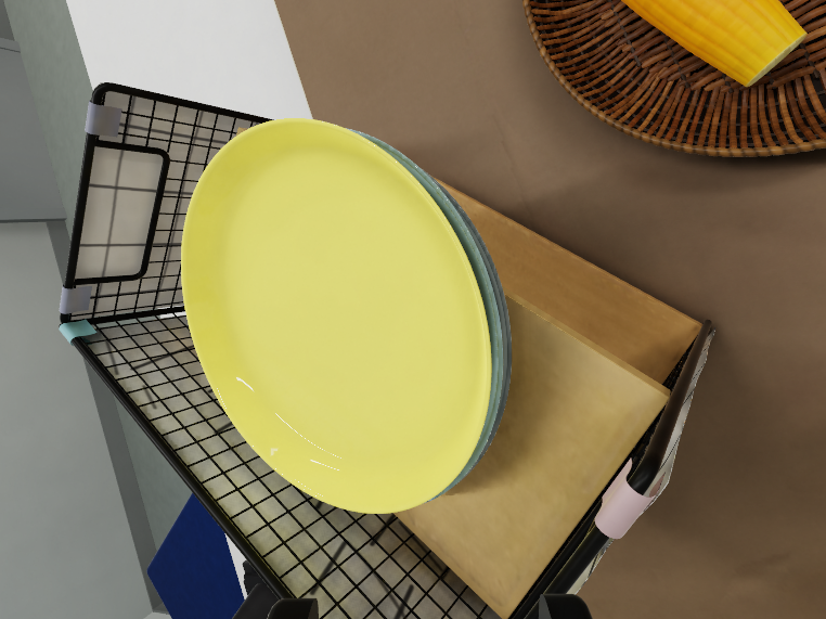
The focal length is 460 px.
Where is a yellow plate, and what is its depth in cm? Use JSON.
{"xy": [286, 255], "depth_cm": 23.2}
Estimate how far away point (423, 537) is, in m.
0.246
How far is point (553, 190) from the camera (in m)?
0.345
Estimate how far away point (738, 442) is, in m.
0.301
